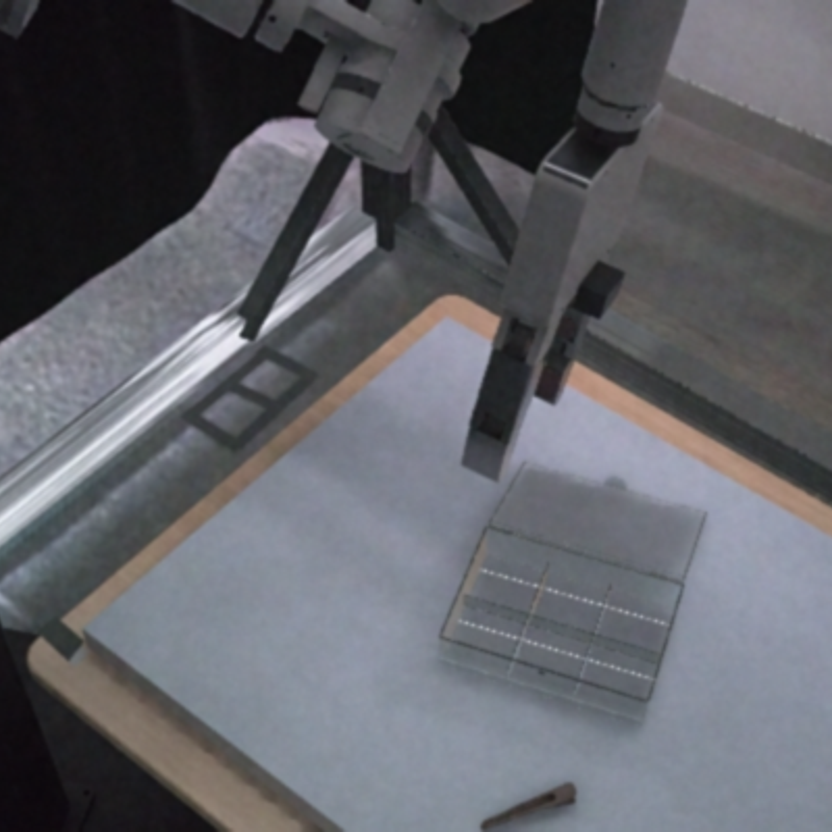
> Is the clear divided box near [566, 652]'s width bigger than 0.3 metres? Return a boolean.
False
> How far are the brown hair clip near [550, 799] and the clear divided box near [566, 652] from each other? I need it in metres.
0.14 metres.
